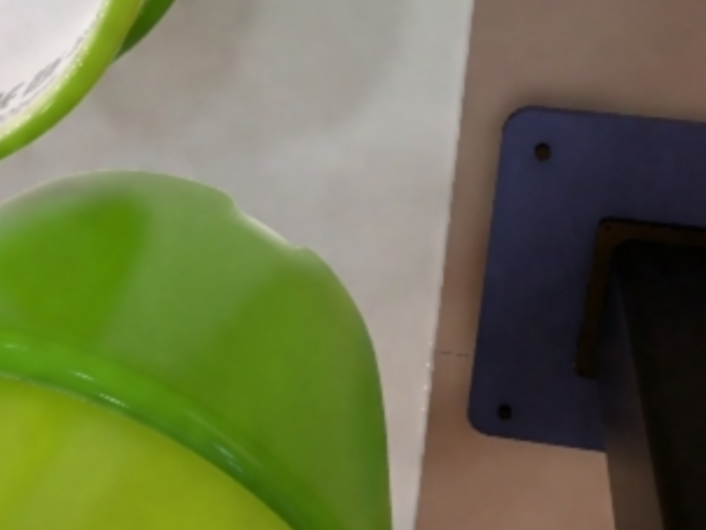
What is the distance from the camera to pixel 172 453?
122mm

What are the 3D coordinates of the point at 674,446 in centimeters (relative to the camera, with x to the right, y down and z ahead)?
(24.4, 13.6, 81.3)

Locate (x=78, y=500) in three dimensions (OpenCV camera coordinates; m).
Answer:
(-0.028, 0.024, 0.108)

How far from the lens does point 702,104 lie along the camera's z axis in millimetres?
1046

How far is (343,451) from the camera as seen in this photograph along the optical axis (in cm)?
14.7

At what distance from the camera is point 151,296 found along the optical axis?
141 mm

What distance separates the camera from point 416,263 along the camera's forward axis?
272 millimetres

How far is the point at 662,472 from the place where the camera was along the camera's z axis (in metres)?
0.798

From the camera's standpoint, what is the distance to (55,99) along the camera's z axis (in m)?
0.145

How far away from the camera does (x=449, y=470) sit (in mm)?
1335

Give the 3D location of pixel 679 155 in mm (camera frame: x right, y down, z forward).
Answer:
(328, -111, 1044)

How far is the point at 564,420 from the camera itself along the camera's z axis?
1.232 metres
